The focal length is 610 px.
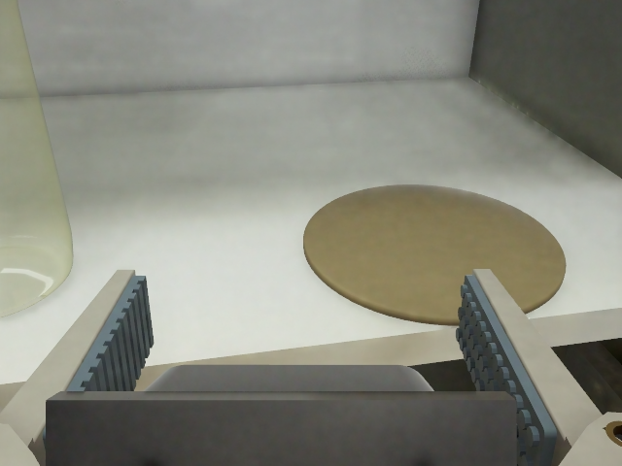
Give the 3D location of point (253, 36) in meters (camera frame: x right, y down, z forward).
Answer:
(-0.039, -0.131, 0.406)

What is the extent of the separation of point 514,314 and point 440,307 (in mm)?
73

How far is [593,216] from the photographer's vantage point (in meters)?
0.263

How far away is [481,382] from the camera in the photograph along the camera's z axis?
129mm

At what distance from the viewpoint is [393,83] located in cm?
43.3

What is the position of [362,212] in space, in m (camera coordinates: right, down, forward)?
(0.021, -0.009, 0.256)

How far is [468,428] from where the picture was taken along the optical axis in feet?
0.114

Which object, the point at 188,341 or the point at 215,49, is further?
the point at 215,49

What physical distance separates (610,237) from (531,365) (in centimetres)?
16.1

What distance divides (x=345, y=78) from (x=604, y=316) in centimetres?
27.5

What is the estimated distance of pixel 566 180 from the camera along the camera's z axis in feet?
0.965

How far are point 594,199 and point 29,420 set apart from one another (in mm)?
254

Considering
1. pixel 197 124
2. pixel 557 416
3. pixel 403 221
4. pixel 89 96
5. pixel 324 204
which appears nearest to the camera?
pixel 557 416

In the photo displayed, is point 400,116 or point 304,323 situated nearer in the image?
point 304,323

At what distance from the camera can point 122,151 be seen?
0.318 m

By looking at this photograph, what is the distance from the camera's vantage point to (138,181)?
0.288 m

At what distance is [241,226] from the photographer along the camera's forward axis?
0.251 metres
